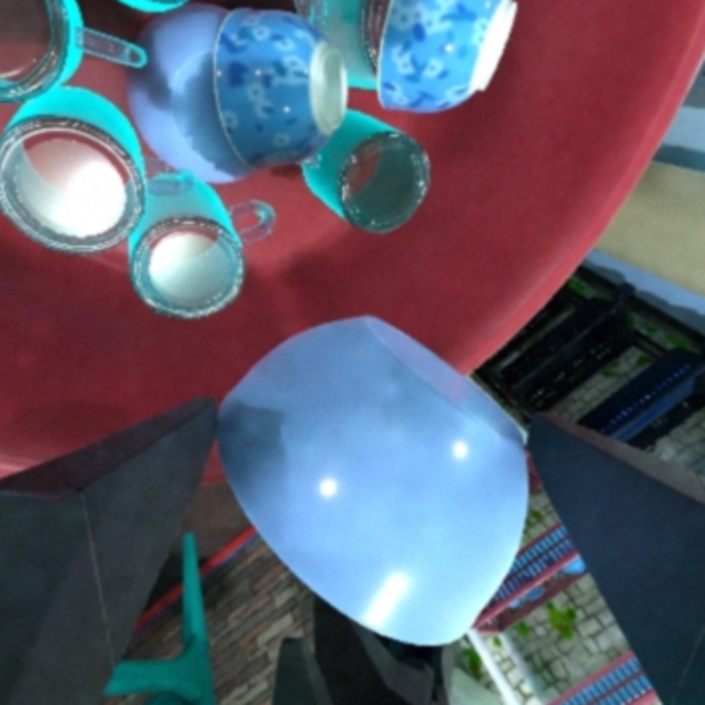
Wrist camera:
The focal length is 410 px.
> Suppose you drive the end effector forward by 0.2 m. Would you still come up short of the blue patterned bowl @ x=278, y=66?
nope
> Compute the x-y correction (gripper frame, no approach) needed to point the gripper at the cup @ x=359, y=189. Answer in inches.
Shift 0.2 in right and 2.5 in up.
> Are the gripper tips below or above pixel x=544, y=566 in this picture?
The gripper tips appear above pixel x=544, y=566 in the picture.
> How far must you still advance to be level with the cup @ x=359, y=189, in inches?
6.6 in along the approach axis.
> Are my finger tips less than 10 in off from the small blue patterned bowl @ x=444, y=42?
yep
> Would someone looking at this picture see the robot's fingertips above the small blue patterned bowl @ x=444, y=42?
Nope.
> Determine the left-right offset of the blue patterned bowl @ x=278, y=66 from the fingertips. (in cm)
My estimate is 3.8 cm left.
